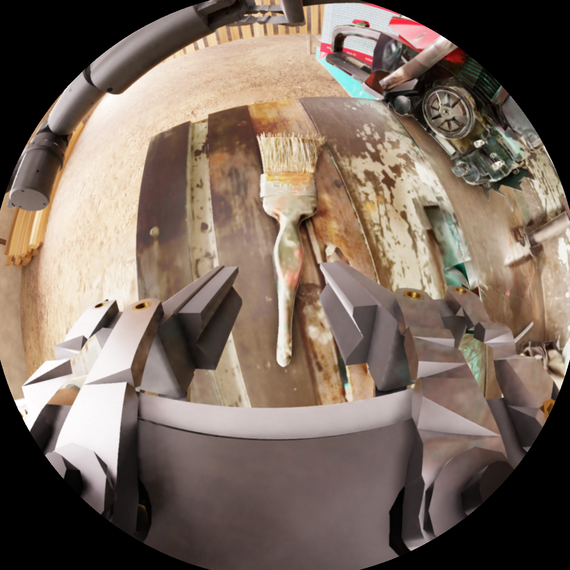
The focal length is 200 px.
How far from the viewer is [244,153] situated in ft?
0.623

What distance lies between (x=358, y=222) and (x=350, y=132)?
13.4 cm

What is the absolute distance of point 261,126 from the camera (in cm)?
19.7

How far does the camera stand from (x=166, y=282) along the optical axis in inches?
6.68

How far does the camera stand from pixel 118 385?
19mm

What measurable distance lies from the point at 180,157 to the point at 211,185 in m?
0.076

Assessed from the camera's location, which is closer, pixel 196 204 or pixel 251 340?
pixel 251 340

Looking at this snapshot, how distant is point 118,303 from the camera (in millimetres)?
1106

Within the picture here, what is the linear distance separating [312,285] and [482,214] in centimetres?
28.2

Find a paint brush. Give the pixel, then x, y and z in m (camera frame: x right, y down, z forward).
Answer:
(299, 160), at (0.014, -0.120, 0.171)

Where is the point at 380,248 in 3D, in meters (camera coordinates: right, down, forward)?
(0.089, -0.034, 0.173)

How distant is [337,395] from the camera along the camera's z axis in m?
0.155

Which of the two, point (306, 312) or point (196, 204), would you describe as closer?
point (306, 312)

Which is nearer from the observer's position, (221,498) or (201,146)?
(221,498)

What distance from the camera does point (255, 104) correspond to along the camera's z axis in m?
0.205

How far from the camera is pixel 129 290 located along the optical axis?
1.117 metres

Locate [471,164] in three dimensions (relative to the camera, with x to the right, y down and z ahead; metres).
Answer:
(0.253, -0.163, 0.156)

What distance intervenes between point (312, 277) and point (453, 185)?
24.8 centimetres
